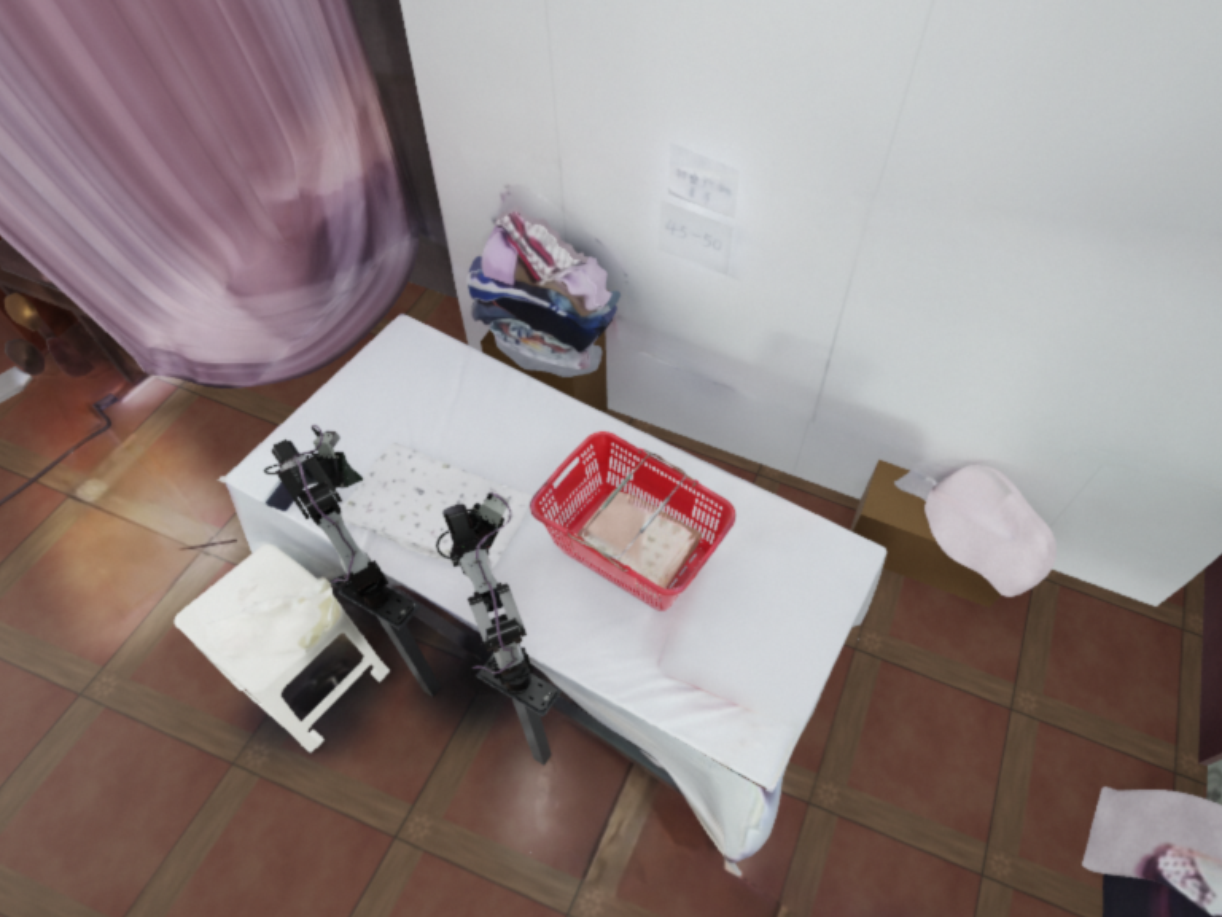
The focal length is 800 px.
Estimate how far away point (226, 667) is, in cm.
226.6
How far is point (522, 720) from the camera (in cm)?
230.5
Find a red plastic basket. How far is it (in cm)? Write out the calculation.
Pixel: (573, 478)
Opposite edges: (558, 467), (703, 565)
Size in the image = sqrt((703 - 558)^2 + (565 - 467)^2) = 175 px
Real size ≈ 49.0 cm
Distance from the camera = focal length * real size / size in the image = 800 * 49.0 / 175 = 224.0 cm
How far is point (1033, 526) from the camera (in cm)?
271.6
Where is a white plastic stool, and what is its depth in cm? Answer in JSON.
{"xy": [241, 586], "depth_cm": 239.1}
